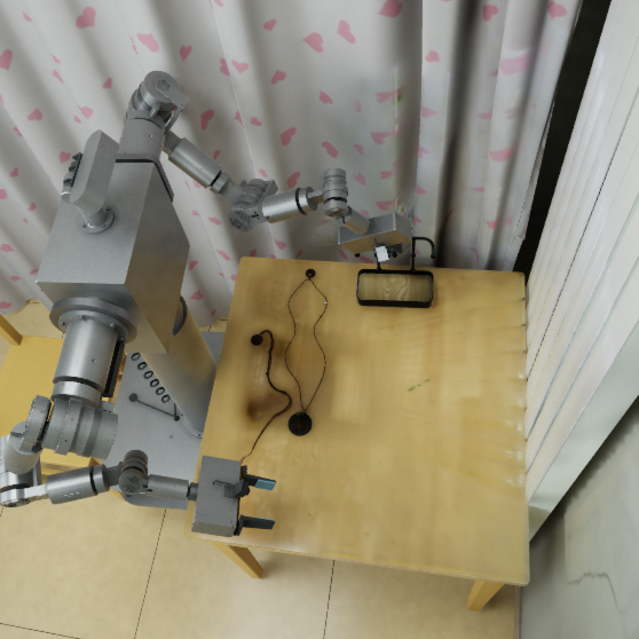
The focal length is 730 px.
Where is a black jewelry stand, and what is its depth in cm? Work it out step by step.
Position in the image: (419, 286)
Edge pixels: (359, 270), (431, 273)
Size in the image = √((431 − 359)² + (273 − 270)²) = 72 px
Real size ≈ 18.9 cm
Distance = focal length × real size ÷ size in the image = 730 × 18.9 ÷ 72 = 191.6 cm
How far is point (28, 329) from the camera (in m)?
3.003
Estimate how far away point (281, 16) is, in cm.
155.7
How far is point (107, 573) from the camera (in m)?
2.469
